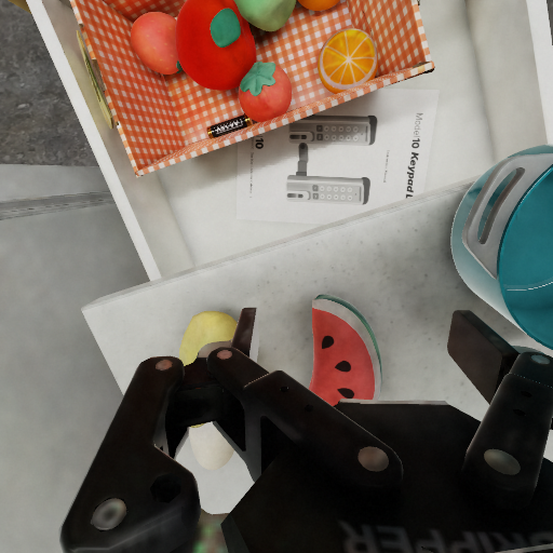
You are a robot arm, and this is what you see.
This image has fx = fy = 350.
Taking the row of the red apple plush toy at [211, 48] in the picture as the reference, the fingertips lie below it.
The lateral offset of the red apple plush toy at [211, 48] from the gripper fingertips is 99 mm left.
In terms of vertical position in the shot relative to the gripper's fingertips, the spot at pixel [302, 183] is further up.
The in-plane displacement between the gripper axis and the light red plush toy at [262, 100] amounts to 55 mm left and 122 mm up.
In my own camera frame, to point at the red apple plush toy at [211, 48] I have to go up.
